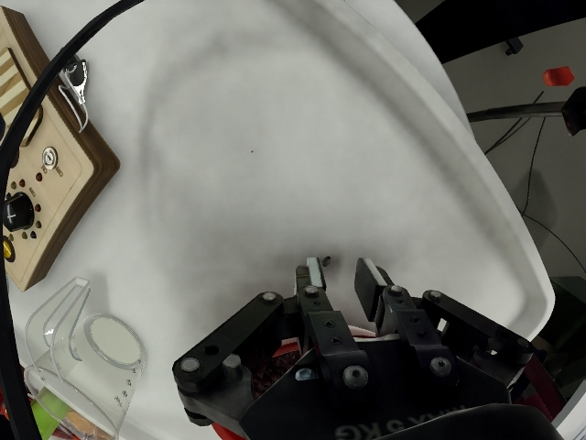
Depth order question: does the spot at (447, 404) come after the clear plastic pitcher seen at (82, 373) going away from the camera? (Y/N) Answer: N
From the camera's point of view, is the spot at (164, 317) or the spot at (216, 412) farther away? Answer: the spot at (164, 317)
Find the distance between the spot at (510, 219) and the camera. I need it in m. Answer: about 0.154m
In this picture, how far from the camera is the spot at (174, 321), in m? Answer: about 0.197m
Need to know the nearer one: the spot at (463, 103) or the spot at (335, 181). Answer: the spot at (335, 181)
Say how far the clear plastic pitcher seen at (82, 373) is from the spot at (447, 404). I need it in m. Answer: about 0.196m
